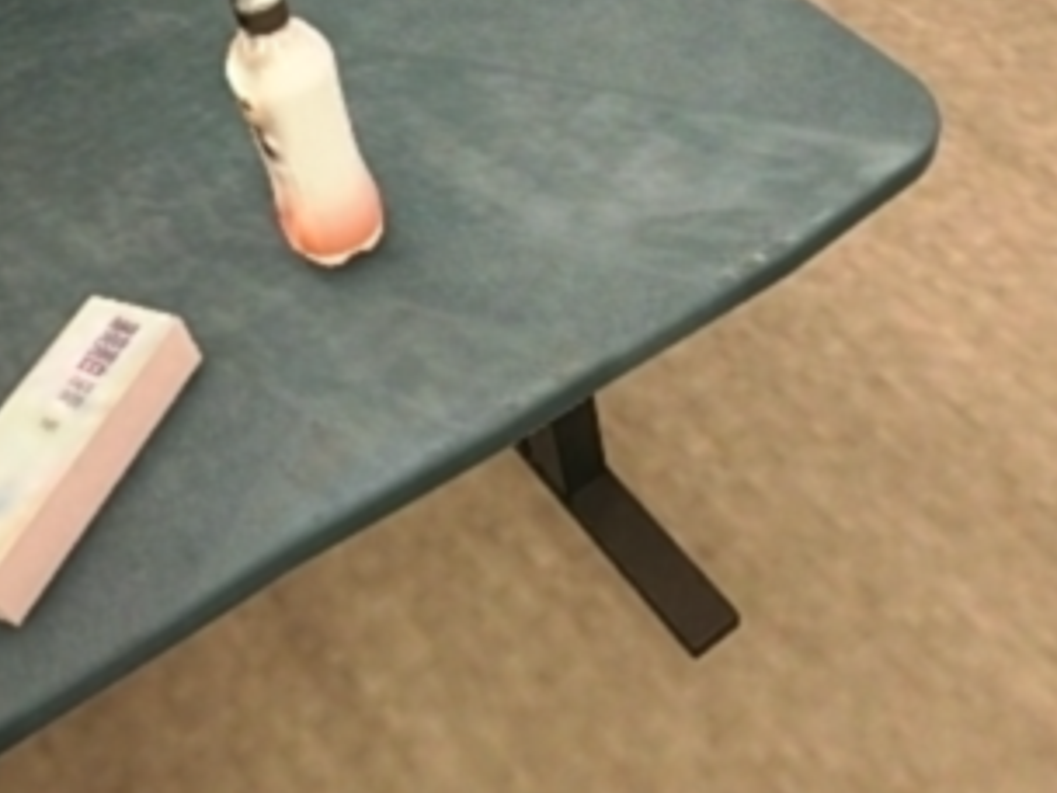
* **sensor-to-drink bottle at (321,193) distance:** 845 millimetres
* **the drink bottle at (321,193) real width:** 55 millimetres
